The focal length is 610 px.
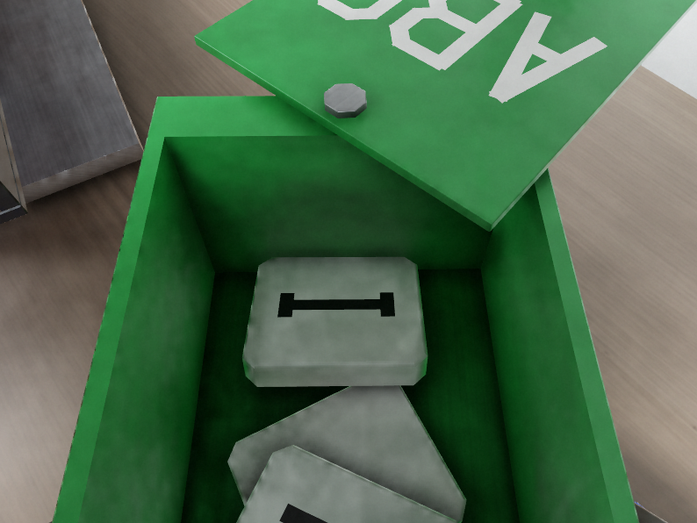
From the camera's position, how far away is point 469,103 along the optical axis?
10.2 centimetres

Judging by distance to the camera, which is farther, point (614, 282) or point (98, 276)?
point (98, 276)

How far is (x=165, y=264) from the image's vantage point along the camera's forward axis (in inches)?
4.00

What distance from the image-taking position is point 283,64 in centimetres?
10.7

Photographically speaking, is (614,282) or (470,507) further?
(614,282)

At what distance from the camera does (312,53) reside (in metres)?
0.109

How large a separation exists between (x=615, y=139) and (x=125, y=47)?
0.260 meters

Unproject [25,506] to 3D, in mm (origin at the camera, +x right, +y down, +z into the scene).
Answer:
(-107, 81, 210)

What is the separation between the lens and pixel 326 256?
133mm

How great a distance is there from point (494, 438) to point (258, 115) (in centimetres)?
7.4

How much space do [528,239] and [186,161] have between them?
0.197 feet

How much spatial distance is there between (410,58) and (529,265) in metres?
0.043

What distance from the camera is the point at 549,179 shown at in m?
0.096

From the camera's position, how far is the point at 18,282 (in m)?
0.257

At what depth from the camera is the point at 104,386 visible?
0.257 ft

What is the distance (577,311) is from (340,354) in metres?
0.045

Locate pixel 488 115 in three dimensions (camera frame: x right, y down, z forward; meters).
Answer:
(0.023, -0.024, 0.100)

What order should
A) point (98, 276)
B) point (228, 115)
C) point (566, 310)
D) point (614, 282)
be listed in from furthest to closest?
1. point (98, 276)
2. point (614, 282)
3. point (228, 115)
4. point (566, 310)

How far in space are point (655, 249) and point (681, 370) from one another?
5.2 cm

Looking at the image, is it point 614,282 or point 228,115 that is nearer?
point 228,115

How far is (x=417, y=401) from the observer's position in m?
0.121

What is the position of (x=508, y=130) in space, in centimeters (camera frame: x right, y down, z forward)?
(2.6, -2.2, 9.8)

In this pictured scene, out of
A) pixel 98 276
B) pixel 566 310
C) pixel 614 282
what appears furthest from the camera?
pixel 98 276
